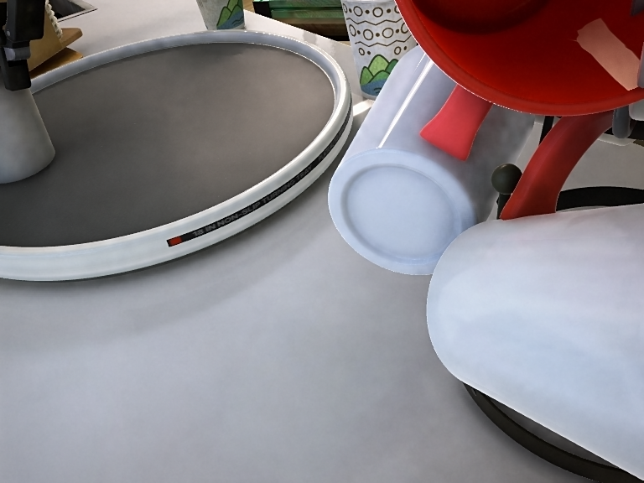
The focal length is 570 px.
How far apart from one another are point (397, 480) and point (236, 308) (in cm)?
17.3

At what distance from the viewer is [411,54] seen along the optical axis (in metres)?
0.318

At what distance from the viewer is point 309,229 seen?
0.479 metres

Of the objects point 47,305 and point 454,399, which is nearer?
point 454,399

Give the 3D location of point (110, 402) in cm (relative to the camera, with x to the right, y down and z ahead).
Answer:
(-13.8, 10.5, 37.1)

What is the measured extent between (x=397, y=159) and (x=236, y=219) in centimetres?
24.4

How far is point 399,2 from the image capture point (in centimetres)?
12.5

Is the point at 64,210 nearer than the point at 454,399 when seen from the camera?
No

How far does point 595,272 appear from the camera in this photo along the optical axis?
0.158 meters

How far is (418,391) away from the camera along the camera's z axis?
34.5 centimetres

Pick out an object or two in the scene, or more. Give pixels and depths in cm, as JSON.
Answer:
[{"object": "tray", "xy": [155, 128], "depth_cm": 60.6}, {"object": "black mug rack", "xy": [620, 476], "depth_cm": 28.0}]

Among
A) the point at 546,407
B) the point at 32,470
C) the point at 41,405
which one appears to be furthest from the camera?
the point at 41,405

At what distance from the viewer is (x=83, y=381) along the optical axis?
1.269 feet

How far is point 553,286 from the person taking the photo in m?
0.169

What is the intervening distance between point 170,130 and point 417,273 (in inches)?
15.73

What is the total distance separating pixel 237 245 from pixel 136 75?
37.0 cm

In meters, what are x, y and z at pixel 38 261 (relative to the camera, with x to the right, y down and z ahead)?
(-0.222, 0.015, 0.446)

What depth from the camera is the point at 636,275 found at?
14.5 centimetres
